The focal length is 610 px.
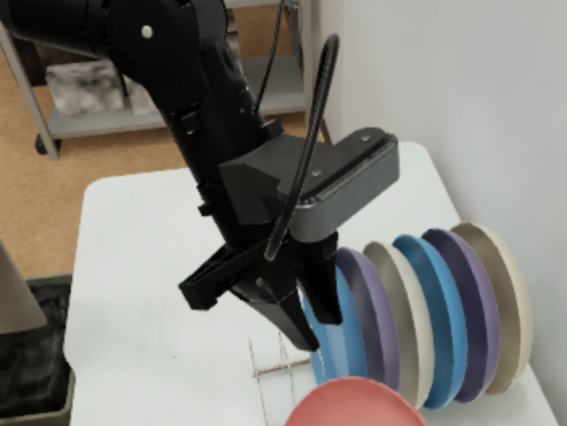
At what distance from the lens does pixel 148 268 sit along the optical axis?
904mm

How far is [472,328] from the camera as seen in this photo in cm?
66.2

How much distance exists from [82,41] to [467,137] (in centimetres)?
70.5

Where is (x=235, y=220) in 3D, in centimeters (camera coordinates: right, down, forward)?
(-3.0, 0.6, 38.7)

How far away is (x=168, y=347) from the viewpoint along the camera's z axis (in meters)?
0.80

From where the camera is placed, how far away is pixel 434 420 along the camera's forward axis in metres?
0.69

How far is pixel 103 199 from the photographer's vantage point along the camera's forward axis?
1.03 m

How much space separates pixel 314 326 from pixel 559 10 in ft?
1.45

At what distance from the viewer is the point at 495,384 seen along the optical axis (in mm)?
679

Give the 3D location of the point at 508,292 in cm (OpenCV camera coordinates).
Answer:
(24.3, 8.8, 64.8)

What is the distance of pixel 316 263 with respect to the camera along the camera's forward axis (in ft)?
1.37

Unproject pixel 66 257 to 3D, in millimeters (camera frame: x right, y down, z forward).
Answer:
(-717, 155, 2036)

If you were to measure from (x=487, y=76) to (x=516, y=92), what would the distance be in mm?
91

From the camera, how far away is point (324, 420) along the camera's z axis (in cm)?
52.3

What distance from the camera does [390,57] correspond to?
4.423 ft
